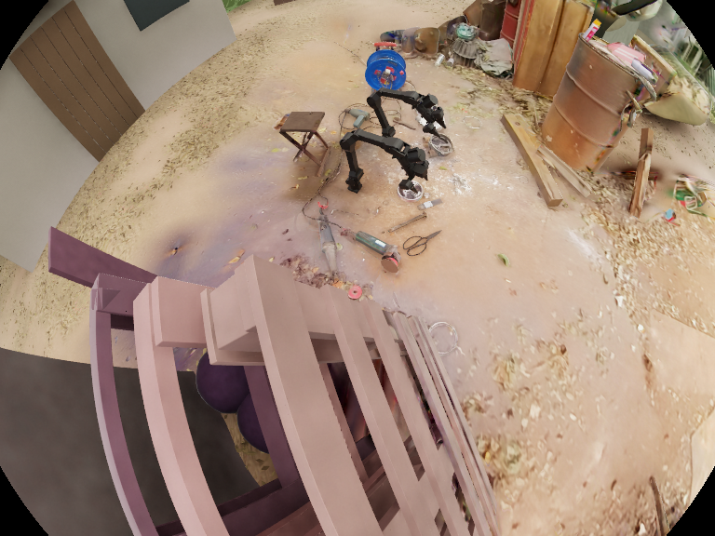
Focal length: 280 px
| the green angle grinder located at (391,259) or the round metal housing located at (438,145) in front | the green angle grinder |
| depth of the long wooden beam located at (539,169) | 1.46 m |
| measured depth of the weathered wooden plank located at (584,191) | 1.41 m |
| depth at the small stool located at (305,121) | 1.43 m |
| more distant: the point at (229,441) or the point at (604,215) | the point at (604,215) |
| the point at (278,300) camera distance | 0.39 m |
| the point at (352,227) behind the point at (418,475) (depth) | 1.00 m |
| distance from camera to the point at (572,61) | 1.07 m |
